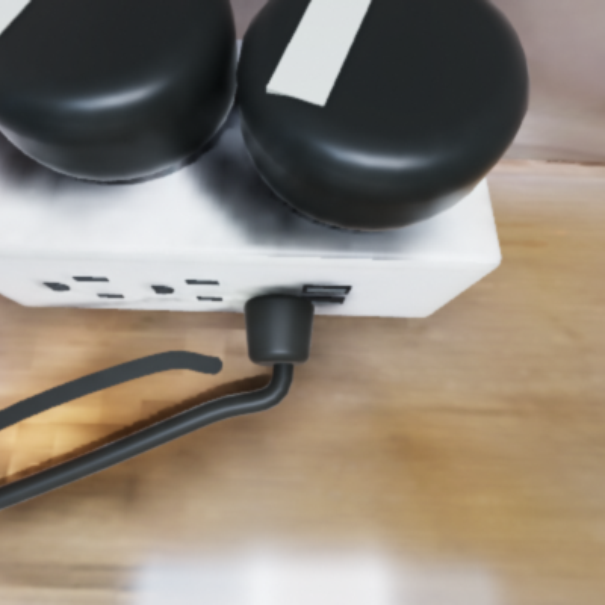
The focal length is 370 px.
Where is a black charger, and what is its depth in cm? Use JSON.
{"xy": [406, 100], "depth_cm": 6.6}
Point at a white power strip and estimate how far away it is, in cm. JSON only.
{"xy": [188, 239], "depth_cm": 8.4}
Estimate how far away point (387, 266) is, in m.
0.086
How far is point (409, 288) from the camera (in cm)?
9.8
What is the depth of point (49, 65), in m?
0.068
